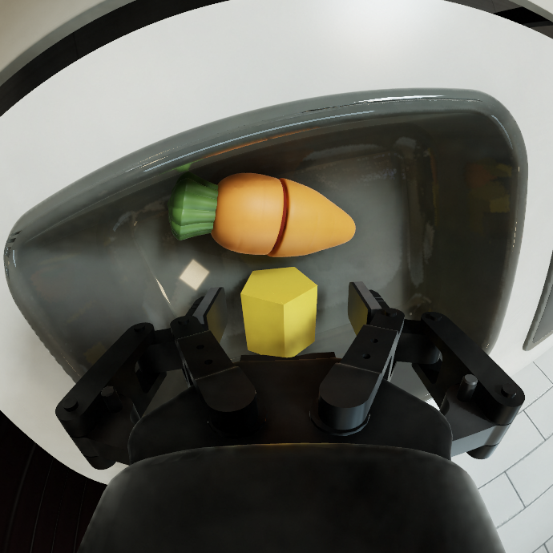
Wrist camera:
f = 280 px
Estimate the distance that separates the yellow block at (x=289, y=317) and the orange toy carrot at (x=309, y=224). Give it in inches. Answer in a sentence. The vector from the yellow block at (x=289, y=317) to the orange toy carrot at (x=309, y=224) has a length of 1.9 inches.
Depth difference? the yellow block at (x=289, y=317) vs. the spot at pixel (x=166, y=135). Give it in inches. Answer in a sentence. How much farther the yellow block at (x=289, y=317) is than the spot at pixel (x=166, y=135) from the camera: 2.5 inches.
The spot at pixel (x=272, y=147) vs the spot at pixel (x=534, y=406): is the first one farther from the camera? Write 1 for yes and 0 for no. 0
